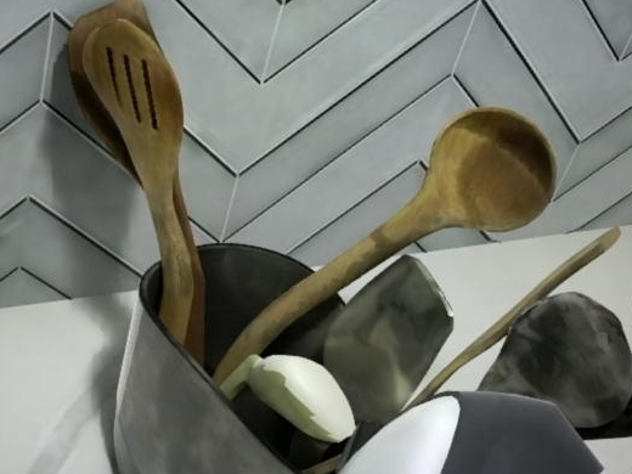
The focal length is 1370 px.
Looking at the round wooden spoon near x=501, y=188 and pixel x=613, y=109, what sits nearer the lens is the round wooden spoon near x=501, y=188.
Looking at the light wooden utensil near x=153, y=112 and pixel x=82, y=376, what sits nearer the lens is the light wooden utensil near x=153, y=112.
Looking at pixel x=208, y=227 and the white rice paddle near x=286, y=391, what sits nearer the lens is the white rice paddle near x=286, y=391.
Looking at pixel x=292, y=315 and pixel x=601, y=224, what sits nearer the lens is pixel x=292, y=315.
